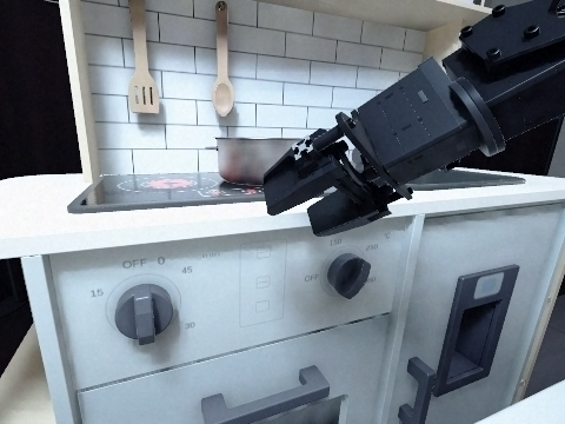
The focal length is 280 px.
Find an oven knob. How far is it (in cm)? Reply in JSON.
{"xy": [341, 276], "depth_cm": 25.3}
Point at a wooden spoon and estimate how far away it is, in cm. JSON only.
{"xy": [224, 88], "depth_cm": 41.7}
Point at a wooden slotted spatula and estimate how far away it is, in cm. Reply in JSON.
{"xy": [139, 28], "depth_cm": 36.3}
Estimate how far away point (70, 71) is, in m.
0.31
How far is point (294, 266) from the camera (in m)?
0.25
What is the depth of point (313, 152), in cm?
13.2
